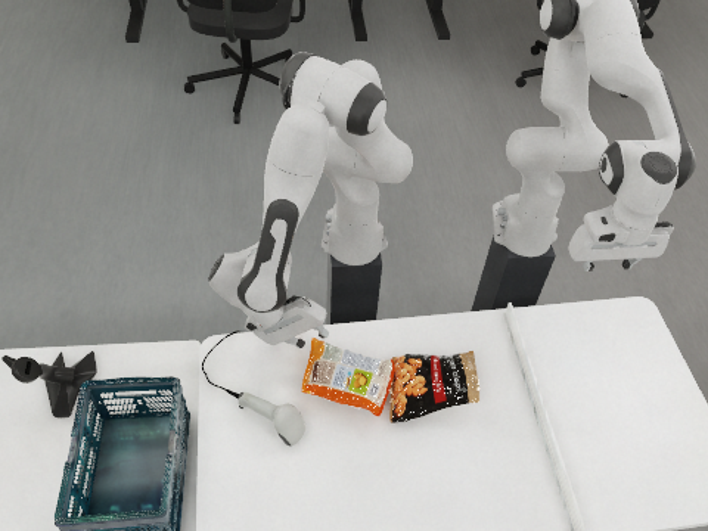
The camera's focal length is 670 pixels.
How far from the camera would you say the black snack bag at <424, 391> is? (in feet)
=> around 5.0 feet
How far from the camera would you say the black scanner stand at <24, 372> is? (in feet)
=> around 4.7 feet
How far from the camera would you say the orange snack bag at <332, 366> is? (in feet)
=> around 5.0 feet
